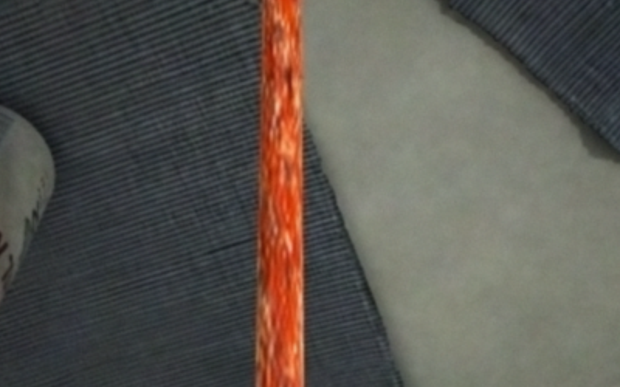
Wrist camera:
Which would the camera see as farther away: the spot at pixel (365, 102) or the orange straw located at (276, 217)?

the spot at pixel (365, 102)

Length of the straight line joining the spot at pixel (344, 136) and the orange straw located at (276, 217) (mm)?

246 mm

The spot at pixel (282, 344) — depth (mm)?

167 mm

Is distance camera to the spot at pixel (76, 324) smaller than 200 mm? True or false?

false

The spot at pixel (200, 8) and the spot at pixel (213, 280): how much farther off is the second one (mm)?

62 mm

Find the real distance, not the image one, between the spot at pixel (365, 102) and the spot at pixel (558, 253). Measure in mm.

124 mm

